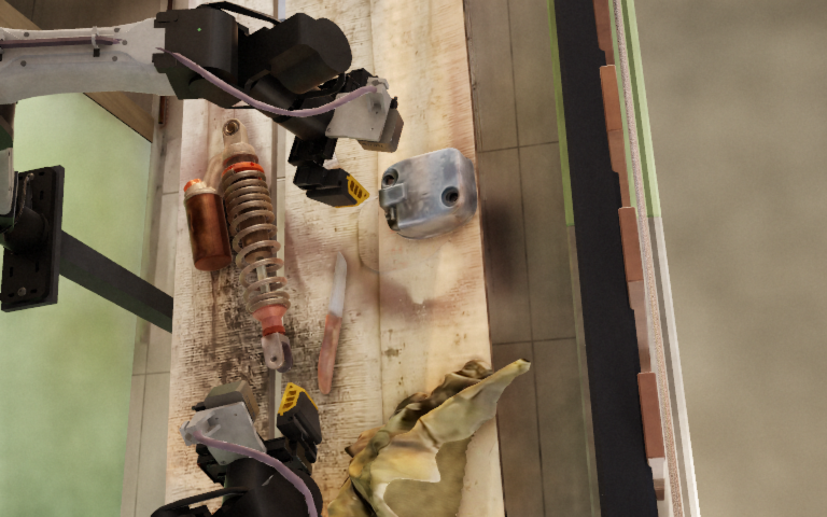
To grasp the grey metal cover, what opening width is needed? About 4.7 in, judging by the image.
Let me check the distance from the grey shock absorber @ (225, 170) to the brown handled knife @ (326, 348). Looks like 10.8 in.
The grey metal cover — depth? Approximately 40.9 in.
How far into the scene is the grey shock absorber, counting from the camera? 45.3 in.
